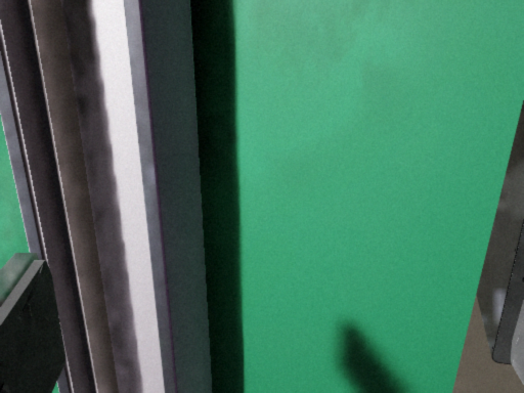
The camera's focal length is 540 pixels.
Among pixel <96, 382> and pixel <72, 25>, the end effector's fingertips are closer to pixel <72, 25>.
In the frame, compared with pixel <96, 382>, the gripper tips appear higher.
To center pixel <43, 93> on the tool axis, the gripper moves 9 cm left and 1 cm up.
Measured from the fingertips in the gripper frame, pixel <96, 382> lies 9 cm left, 14 cm down and 13 cm forward.
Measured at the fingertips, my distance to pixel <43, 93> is 15 cm.
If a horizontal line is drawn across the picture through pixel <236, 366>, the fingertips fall above it.
